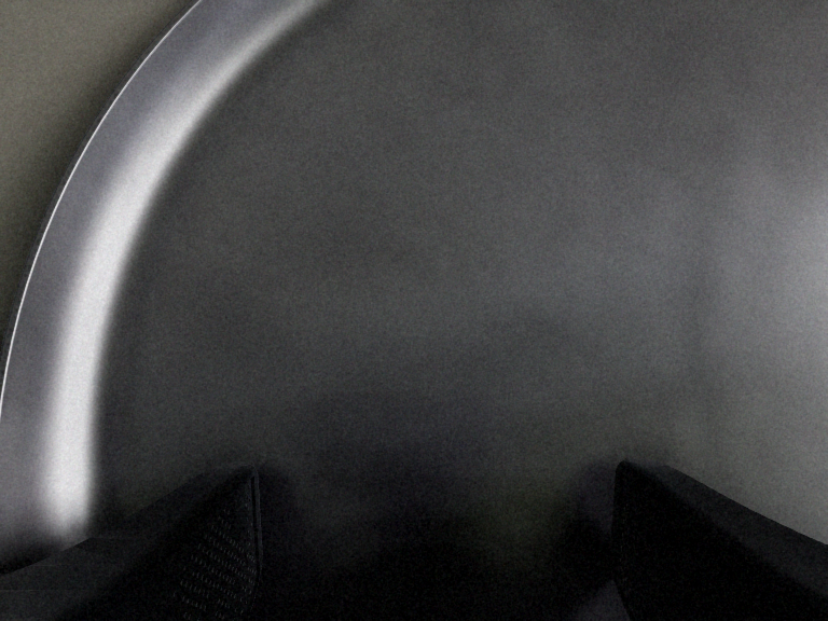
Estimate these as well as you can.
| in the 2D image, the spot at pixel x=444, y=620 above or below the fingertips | below |
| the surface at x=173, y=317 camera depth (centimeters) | 13 |
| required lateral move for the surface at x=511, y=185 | right |
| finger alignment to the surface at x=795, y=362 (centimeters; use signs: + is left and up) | (-7, 2) |
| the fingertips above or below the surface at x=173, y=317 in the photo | below |
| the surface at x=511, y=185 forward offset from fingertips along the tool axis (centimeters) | 4 |
